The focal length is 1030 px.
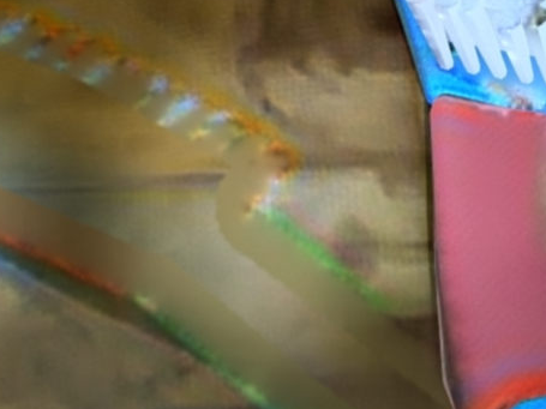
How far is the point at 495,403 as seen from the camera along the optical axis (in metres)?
0.20

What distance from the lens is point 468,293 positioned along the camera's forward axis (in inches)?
7.95

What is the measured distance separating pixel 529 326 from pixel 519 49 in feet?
0.18

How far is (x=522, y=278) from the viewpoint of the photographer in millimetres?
203

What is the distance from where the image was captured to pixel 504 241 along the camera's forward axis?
0.20 metres

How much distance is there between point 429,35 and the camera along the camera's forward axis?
0.21 meters

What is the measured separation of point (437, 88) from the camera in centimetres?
21.6

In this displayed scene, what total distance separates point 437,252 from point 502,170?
0.071 ft

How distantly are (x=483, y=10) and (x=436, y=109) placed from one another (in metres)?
0.02

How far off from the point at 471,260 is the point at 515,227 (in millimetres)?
12

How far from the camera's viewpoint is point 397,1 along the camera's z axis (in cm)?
22.6

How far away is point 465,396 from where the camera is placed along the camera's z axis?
0.20 metres

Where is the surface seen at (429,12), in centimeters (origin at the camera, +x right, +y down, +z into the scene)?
(3.0, -3.7, 20.1)

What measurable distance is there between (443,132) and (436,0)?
0.090ft

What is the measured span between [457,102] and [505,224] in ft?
0.09

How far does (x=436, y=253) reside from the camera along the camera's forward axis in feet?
0.68

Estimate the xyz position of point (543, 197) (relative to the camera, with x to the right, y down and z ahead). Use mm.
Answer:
(55, -1, 208)

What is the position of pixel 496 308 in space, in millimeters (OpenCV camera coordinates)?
(44, 21, 201)
